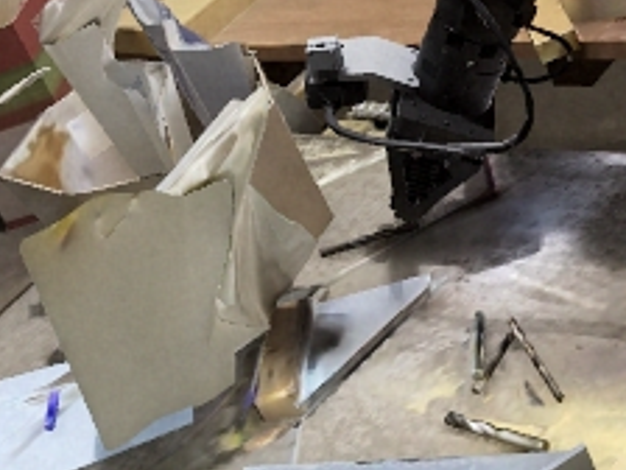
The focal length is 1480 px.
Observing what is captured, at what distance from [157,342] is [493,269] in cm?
22.7

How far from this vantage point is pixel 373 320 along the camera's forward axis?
0.982 meters

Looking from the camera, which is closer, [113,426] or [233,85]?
[113,426]

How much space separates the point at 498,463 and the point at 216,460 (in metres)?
0.207

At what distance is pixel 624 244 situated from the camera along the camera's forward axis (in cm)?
95.2

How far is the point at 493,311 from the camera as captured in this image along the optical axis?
95.1 centimetres

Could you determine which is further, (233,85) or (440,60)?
(233,85)

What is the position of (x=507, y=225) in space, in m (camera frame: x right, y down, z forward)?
(0.135, -0.007, 1.025)

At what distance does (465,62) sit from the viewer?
94.9 centimetres

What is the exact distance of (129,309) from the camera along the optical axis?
93.9 cm

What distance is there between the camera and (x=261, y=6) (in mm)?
1506

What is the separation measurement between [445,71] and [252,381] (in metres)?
0.244

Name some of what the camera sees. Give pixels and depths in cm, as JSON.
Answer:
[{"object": "triangular metal plate", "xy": [331, 337], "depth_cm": 98.4}, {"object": "crumpled plastic bag", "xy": [107, 93], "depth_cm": 105.5}]

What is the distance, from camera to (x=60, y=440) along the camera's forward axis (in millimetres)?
1024

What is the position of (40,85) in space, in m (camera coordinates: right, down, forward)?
(-0.230, -0.127, 1.255)

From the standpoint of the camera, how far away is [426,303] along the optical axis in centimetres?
98.8

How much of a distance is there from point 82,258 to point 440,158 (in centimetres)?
24.8
